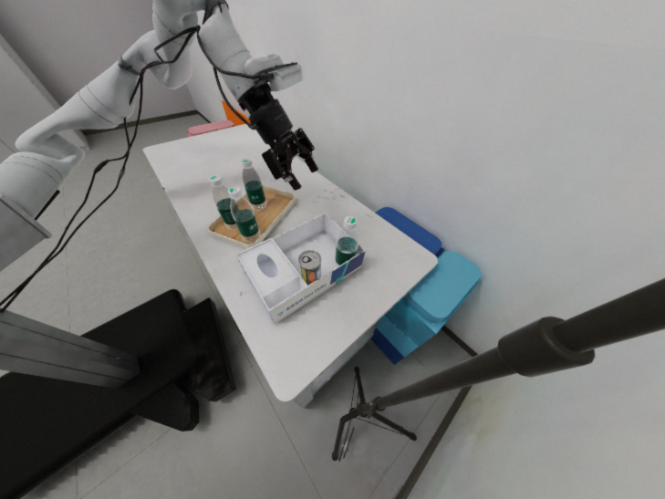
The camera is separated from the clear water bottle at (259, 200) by 751 mm.
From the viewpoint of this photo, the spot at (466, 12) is 465 mm away.
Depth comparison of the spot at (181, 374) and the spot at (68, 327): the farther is the spot at (68, 327).
